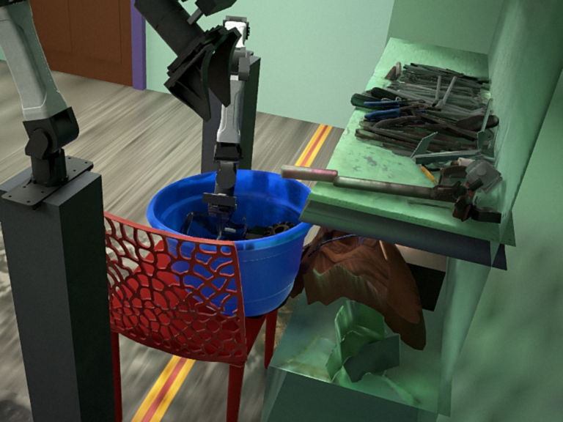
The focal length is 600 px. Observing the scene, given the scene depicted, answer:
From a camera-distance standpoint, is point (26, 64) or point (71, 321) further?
point (71, 321)

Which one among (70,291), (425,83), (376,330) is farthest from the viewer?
(425,83)

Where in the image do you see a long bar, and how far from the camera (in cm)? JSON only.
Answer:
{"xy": [370, 185], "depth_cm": 124.6}

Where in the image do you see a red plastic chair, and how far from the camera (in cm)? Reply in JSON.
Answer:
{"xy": [176, 323], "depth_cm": 168.7}

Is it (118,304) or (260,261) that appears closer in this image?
(260,261)

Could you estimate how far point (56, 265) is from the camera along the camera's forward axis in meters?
1.176

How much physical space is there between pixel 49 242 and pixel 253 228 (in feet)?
2.785

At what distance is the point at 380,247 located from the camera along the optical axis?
161.9 cm

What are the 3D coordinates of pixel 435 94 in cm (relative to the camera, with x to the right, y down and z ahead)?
(46.6, -35.1, 180.5)

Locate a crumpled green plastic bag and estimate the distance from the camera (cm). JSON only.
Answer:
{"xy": [348, 321], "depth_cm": 137.0}

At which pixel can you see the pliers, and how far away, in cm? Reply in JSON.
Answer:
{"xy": [468, 135], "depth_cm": 153.3}

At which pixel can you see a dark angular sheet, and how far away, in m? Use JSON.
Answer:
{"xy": [366, 359], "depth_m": 1.421}

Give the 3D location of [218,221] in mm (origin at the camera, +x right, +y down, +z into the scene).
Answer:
(-184, 31, 1755)

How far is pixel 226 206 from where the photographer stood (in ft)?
5.591

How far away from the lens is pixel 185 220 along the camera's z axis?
6.021 feet

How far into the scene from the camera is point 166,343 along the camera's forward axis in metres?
1.638

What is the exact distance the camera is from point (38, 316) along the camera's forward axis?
127.0cm

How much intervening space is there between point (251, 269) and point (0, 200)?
65.2 cm

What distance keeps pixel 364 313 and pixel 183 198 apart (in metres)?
0.757

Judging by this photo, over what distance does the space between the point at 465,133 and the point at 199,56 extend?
0.892m

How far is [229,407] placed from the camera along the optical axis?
1709 mm

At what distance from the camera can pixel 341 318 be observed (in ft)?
4.532
